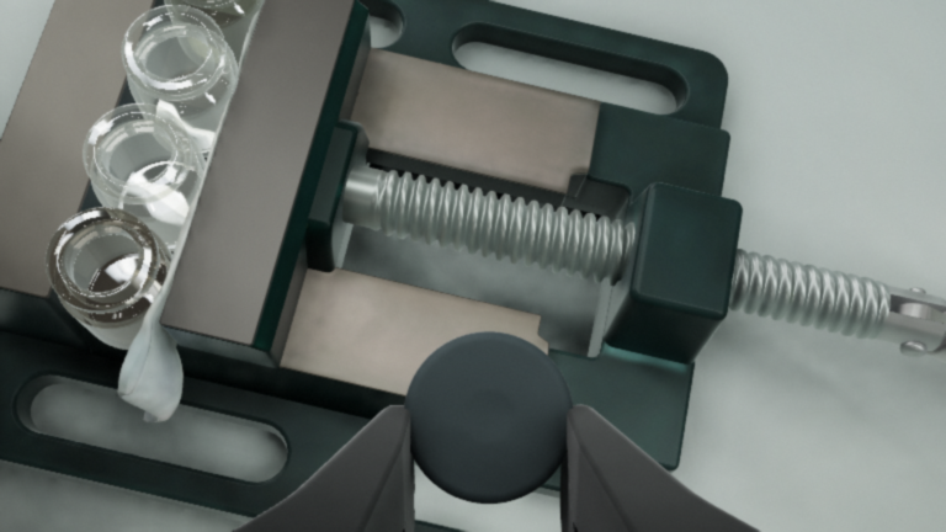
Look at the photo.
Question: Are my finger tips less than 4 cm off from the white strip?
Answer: No.

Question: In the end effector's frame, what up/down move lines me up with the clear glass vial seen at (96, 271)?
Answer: 2.3 cm down.

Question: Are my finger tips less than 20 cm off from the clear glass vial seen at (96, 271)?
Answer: Yes.

